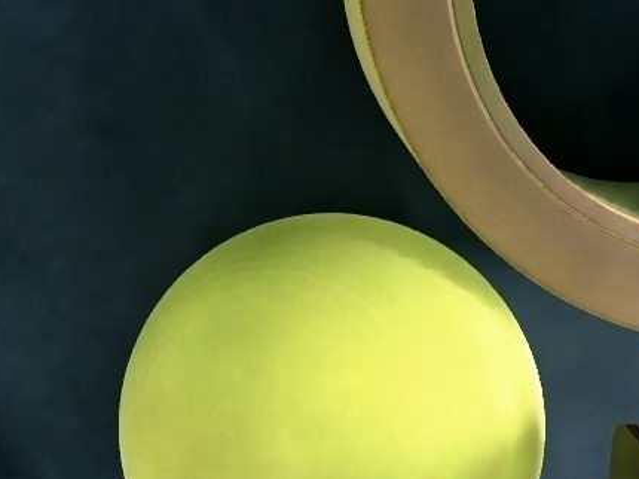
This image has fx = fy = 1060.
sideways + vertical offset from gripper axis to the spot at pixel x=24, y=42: 4.6 centimetres left / 5.8 centimetres up
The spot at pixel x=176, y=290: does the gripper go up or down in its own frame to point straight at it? up
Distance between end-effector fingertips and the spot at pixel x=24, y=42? 8.8 centimetres
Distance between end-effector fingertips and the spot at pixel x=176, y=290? 3.1 centimetres
